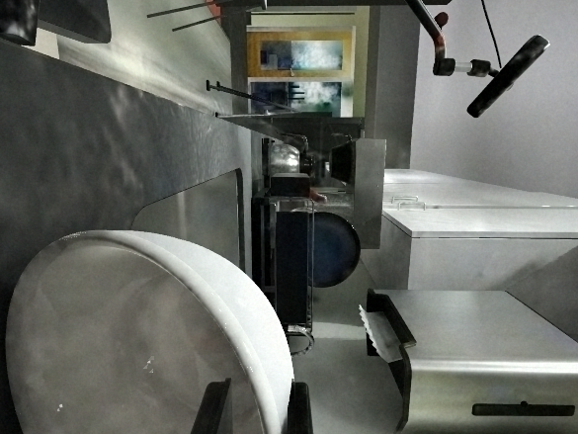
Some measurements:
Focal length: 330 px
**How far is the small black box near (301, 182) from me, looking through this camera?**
86.8 centimeters

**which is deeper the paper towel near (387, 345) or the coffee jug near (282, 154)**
the coffee jug

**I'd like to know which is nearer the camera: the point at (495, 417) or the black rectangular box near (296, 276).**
the point at (495, 417)

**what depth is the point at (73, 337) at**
14.5 centimeters

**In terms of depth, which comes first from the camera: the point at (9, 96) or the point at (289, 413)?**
the point at (289, 413)

